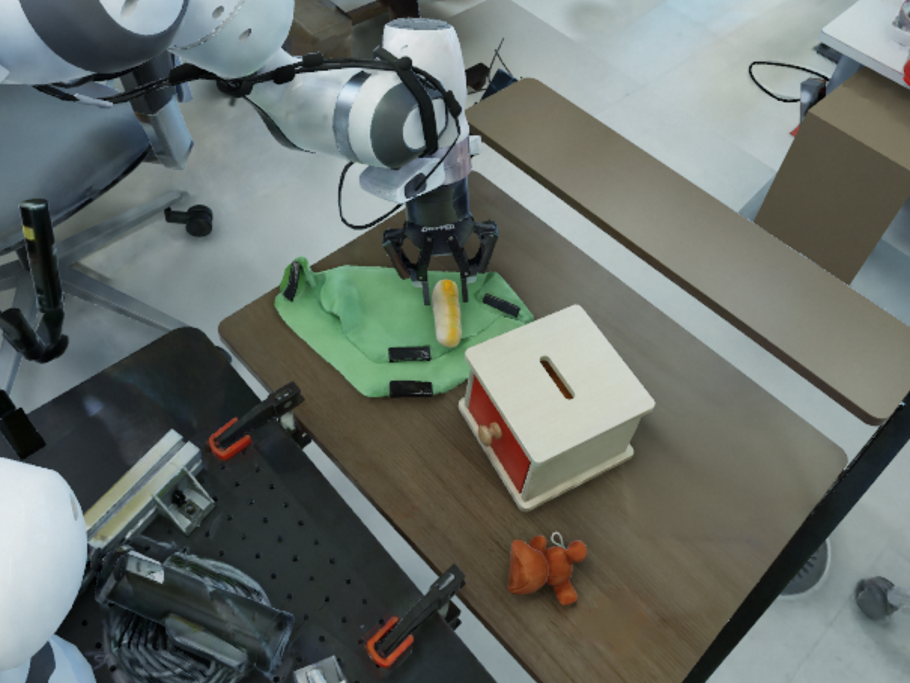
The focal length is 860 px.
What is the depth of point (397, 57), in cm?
85.8
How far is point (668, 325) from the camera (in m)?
1.108
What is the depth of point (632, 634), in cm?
83.9
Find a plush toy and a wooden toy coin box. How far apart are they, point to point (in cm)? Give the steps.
Plush toy: pixel (549, 569), depth: about 84.8 cm
Wooden toy coin box: pixel (512, 412), depth: about 86.9 cm
Difference in the image plane: about 15.4 cm
Depth difference = 86.9 - 84.8 = 2.1 cm
Total distance = sqrt(difference in the image plane^2 + depth difference^2) = sqrt(15.4^2 + 2.1^2) = 15.5 cm
